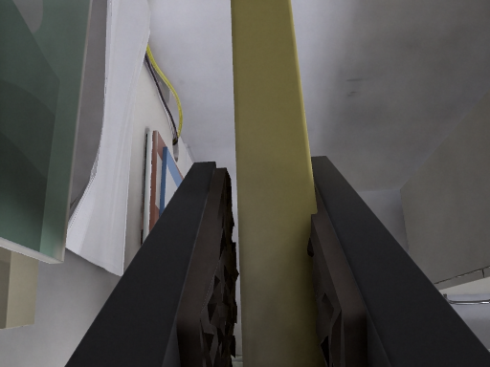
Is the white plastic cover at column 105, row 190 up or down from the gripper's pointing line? down
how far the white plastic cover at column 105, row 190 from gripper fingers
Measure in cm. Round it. 34
